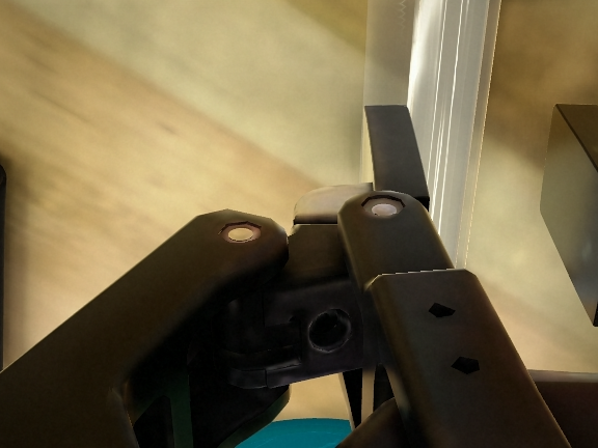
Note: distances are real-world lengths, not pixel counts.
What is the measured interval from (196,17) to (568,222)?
71 millimetres

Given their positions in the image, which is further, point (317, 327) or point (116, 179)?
point (116, 179)

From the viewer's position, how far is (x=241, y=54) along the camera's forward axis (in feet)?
0.55

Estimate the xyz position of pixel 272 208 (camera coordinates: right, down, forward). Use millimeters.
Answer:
(-5, -3, 188)

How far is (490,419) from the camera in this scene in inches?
3.21

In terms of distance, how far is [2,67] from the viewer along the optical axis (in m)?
0.17

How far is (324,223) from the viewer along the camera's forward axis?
13.7cm

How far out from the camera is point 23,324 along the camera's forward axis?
0.20 meters

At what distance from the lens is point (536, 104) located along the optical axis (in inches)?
6.92

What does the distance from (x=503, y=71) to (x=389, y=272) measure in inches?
2.93

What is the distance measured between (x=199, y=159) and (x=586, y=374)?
0.325ft

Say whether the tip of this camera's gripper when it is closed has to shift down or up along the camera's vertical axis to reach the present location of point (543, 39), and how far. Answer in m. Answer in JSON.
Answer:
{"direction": "up", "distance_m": 0.021}

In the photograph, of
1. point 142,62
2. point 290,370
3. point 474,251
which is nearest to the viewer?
point 290,370

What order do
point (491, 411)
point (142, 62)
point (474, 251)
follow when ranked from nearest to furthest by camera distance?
point (491, 411)
point (142, 62)
point (474, 251)

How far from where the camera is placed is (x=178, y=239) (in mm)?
118

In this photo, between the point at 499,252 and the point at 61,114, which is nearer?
the point at 61,114

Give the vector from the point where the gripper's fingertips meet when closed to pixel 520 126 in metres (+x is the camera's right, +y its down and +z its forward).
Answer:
(0.010, -0.007, 0.008)

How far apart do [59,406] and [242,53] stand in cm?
9.2

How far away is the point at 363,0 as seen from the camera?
163mm

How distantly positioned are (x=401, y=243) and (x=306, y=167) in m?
0.07

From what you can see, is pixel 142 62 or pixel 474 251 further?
pixel 474 251

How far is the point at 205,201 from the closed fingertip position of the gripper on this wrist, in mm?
53

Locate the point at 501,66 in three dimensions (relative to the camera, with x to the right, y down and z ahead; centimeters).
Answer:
(3.6, -2.8, 17.1)

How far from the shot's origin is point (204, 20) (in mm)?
164

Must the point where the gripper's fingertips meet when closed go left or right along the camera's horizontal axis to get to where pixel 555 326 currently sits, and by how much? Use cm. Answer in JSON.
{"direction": "right", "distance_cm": 2.5}

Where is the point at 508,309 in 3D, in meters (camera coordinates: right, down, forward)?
(0.045, 0.018, 0.206)

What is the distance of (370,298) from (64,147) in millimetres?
94
